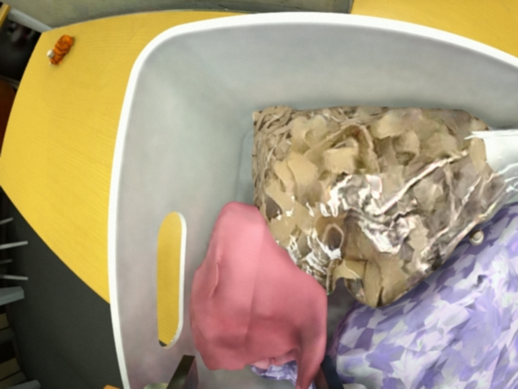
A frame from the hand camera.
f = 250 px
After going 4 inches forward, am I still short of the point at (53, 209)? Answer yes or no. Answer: yes
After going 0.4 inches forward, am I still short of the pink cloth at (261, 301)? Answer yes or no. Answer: yes
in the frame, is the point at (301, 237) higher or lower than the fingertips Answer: higher
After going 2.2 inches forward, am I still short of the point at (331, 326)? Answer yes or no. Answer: yes
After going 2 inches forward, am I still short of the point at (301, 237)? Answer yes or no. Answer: no
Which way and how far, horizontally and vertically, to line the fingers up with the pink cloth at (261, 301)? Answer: 0.1 inches to the right / 1.4 inches up
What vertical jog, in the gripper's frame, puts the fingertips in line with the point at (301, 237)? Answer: 3.0 inches up
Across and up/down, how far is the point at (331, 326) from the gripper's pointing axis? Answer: 3.1 inches to the right / 1.4 inches down
